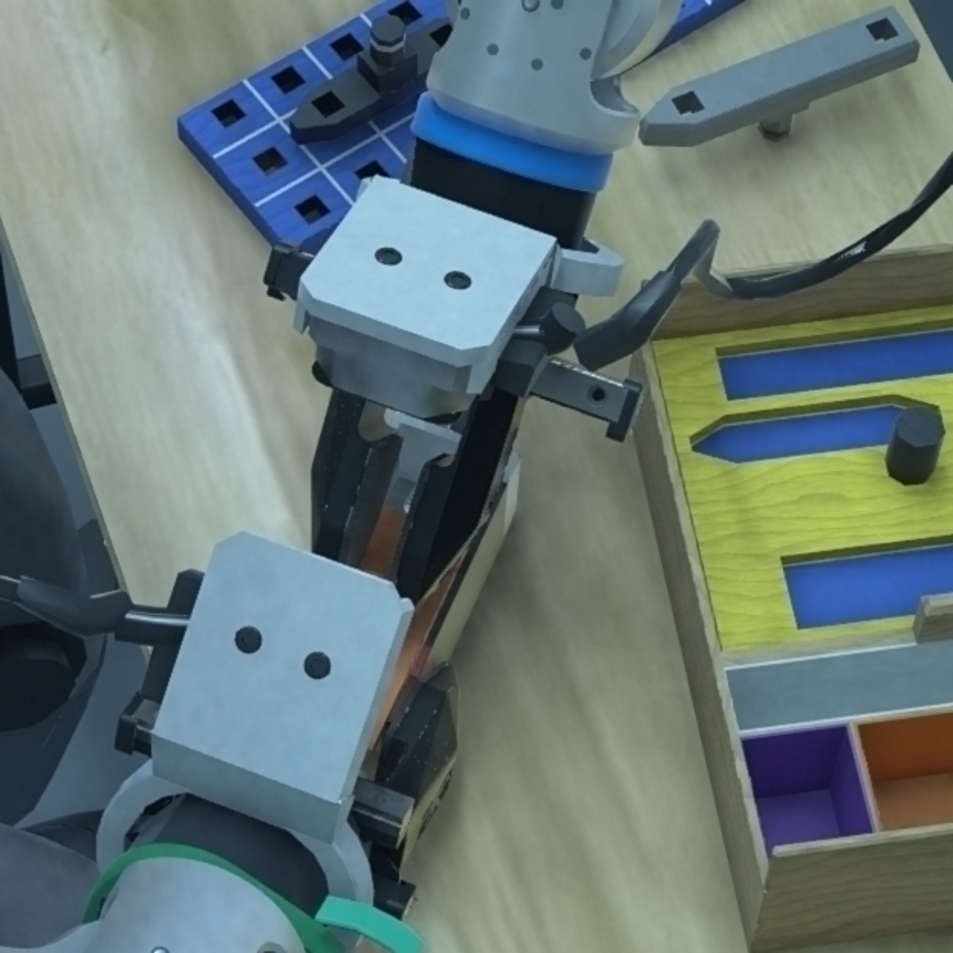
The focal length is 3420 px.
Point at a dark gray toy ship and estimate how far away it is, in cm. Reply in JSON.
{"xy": [352, 106], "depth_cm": 102.5}
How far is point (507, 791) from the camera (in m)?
0.934
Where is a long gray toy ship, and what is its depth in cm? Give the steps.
Pixel: (828, 60)
Opposite edges: (644, 145), (919, 41)
Apparent size = √((919 - 644)² + (145 - 41)²) = 294 px
Physical size ≈ 9.0 cm
Depth = focal length · physical size / apparent size = 3420 · 9.0 / 294 = 104.7 cm
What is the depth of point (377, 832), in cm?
86.7
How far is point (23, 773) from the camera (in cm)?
139.8
